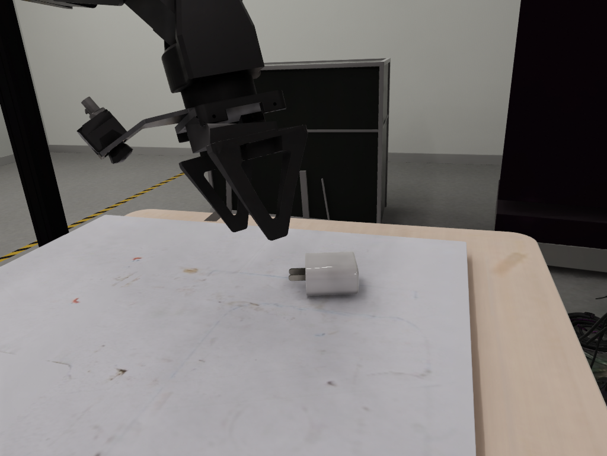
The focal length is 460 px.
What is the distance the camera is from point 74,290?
461mm

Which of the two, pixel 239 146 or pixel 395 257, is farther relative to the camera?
pixel 395 257

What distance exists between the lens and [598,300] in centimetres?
175.2

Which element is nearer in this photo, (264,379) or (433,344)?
(264,379)

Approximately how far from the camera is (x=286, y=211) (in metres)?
0.329

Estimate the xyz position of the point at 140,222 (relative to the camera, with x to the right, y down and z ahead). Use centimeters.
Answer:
(-22.5, -0.7, 63.8)

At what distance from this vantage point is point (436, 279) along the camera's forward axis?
1.480ft

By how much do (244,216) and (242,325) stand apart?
99 mm

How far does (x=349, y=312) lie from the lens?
0.403m

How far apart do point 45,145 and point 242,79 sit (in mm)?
1707

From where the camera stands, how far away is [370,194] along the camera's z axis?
2331mm

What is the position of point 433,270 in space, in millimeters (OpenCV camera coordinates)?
(132, 43, 470)

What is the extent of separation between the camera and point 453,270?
46.8cm

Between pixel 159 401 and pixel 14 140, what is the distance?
5.747ft

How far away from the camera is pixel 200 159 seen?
16.18 inches

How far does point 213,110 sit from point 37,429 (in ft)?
0.761

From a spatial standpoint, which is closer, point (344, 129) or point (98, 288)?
point (98, 288)
